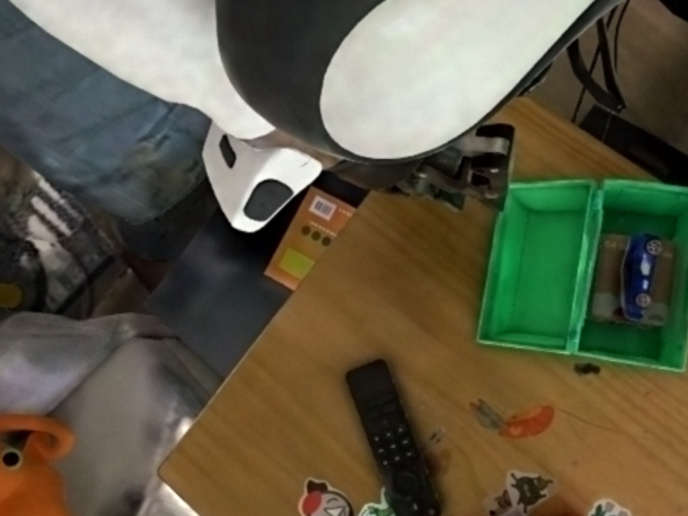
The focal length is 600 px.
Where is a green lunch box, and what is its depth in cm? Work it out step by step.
Position in the image: (529, 260)
Opposite edges: (583, 355), (608, 178)
Apparent size = √((608 - 583)² + (355 - 178)²) = 179 px
True size ≈ 14.8 cm
Distance from the camera = focal length · true size / apparent size = 600 · 14.8 / 179 = 49.6 cm
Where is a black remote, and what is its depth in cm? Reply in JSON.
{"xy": [397, 474], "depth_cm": 53.7}
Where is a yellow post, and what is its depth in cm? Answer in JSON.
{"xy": [12, 272], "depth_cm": 168.9}
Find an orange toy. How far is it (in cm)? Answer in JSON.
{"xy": [21, 506], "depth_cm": 103.0}
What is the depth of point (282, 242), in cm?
114.8
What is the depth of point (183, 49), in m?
0.24
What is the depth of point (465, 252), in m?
0.55
